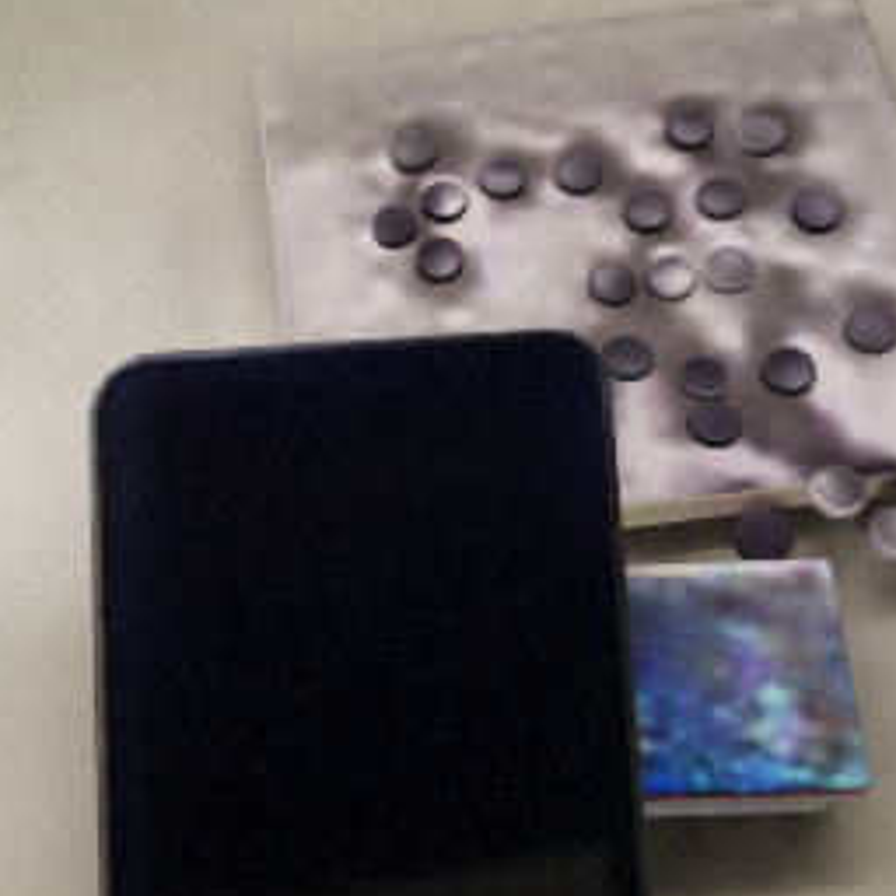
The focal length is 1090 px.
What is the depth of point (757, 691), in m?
0.162
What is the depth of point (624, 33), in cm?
22.1
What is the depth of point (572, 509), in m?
0.153
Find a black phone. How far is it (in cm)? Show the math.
Location: (355, 589)
Edges: (98, 885), (650, 872)
Size in the image = sqrt((650 - 98)^2 + (885 - 872)^2) = 552 px
Physical size: about 7.5 cm
Distance from the camera = focal length * physical size / size in the image = 1090 * 7.5 / 552 = 14.8 cm
